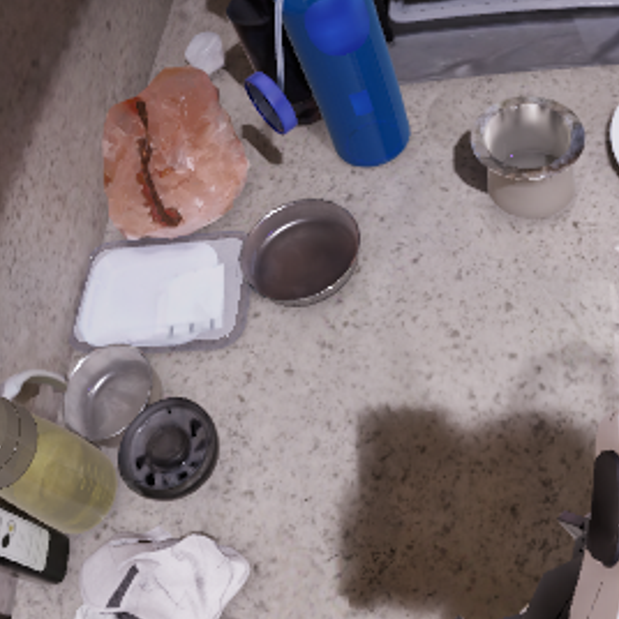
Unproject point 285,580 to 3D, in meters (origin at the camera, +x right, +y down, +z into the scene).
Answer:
(-0.021, 0.242, 0.635)

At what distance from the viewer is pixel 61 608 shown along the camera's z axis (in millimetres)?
681

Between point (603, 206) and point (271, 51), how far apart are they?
1.299 feet

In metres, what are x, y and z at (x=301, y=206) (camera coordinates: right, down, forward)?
(-0.009, -0.115, 0.827)

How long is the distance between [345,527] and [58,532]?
0.297 metres

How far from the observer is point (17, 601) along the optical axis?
0.699 metres

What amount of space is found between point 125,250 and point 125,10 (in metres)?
0.401

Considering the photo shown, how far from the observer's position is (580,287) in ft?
2.303

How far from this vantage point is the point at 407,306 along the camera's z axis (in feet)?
2.449

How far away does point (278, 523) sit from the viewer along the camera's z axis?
66.6 centimetres

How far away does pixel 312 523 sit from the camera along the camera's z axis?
65.7 centimetres

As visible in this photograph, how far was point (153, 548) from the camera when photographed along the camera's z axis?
0.652 m

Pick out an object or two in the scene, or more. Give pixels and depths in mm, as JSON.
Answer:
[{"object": "metal cup", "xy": [523, 144], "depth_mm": 792}]

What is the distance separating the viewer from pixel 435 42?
938mm
